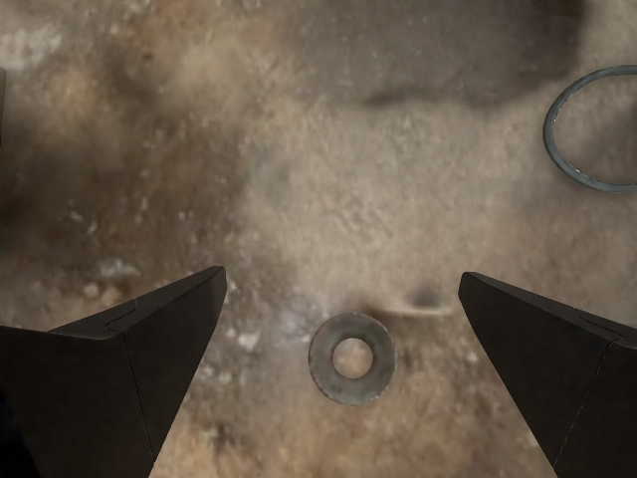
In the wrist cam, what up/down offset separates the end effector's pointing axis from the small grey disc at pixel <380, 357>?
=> About 8.1 centimetres down.
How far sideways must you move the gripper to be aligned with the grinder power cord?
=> 14.7 centimetres right, roughly.
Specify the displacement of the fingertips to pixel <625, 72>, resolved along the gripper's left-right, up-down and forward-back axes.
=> 19.6 centimetres right, 8.8 centimetres up and 12.7 centimetres forward in the hand's frame.
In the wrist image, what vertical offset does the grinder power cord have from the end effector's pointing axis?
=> The grinder power cord is 3.4 centimetres up.
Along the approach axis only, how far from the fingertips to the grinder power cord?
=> It's 10.2 centimetres.
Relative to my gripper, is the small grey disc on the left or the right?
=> Right, no doubt.
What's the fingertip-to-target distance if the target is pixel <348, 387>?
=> Close to 10.7 centimetres.
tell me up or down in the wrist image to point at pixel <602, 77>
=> In the picture, up.
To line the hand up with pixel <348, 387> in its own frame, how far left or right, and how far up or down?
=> The sideways and vertical offset from the gripper's axis to pixel <348, 387> is 1.0 centimetres right and 9.7 centimetres down.
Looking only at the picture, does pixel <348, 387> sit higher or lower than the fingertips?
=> In the picture, pixel <348, 387> appears lower than the fingertips.
